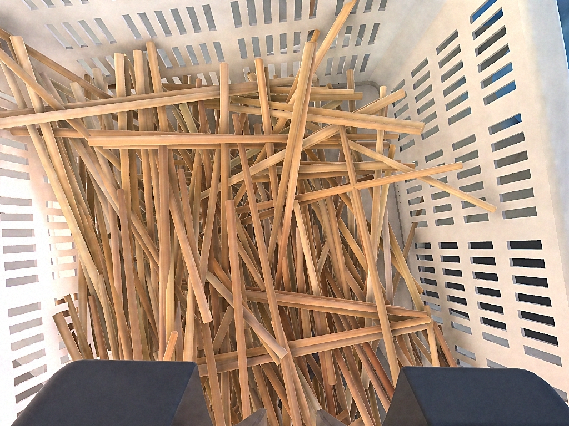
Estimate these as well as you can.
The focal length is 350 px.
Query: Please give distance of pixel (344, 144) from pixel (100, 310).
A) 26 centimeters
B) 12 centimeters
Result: A)
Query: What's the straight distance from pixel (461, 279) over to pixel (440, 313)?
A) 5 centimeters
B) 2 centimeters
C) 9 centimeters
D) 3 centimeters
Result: A)
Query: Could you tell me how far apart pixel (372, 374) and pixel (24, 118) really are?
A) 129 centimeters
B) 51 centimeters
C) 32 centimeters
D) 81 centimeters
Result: C)
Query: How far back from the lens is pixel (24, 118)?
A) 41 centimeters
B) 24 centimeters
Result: B)
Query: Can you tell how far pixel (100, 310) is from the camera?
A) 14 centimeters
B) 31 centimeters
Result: B)
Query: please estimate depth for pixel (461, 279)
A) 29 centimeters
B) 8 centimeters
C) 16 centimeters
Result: A)
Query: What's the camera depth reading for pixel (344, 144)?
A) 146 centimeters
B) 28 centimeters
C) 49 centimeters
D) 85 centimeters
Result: B)
